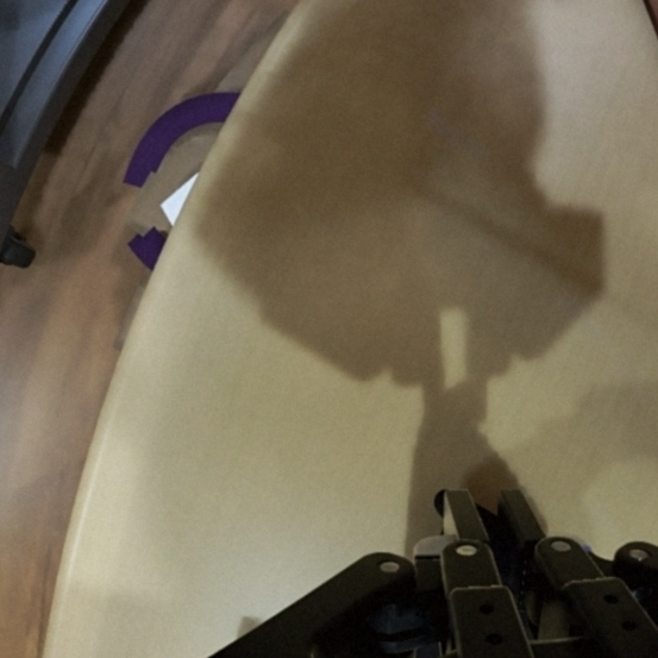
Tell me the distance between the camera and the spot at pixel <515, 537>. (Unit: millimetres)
133

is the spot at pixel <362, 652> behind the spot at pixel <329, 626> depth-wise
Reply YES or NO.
YES

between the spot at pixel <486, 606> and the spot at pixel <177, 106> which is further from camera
spot at pixel <177, 106>

